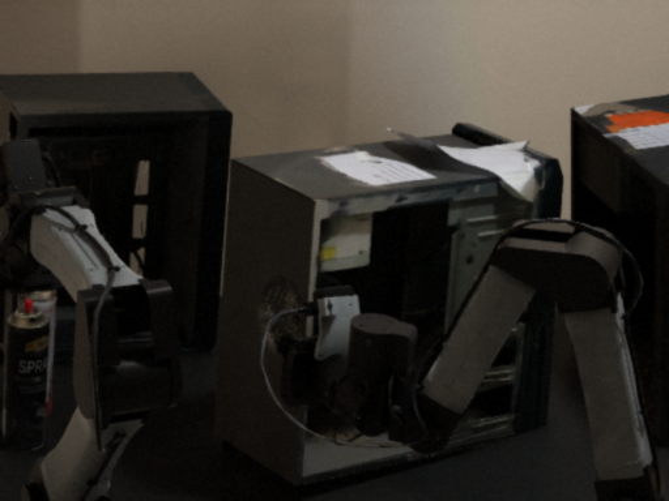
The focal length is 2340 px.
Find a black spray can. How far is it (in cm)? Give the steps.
Position in the image: (30, 402)
Edges: (22, 451), (28, 299)
Size in the image = √((28 − 22)² + (451 − 299)²) = 152 px
True size ≈ 19.1 cm
Distance from the camera = focal length × true size / size in the image = 2340 × 19.1 / 152 = 294.0 cm
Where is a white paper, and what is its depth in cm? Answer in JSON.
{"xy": [502, 159], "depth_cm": 282.4}
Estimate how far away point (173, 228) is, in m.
3.219
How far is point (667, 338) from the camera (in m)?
2.846
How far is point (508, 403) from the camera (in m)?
2.940
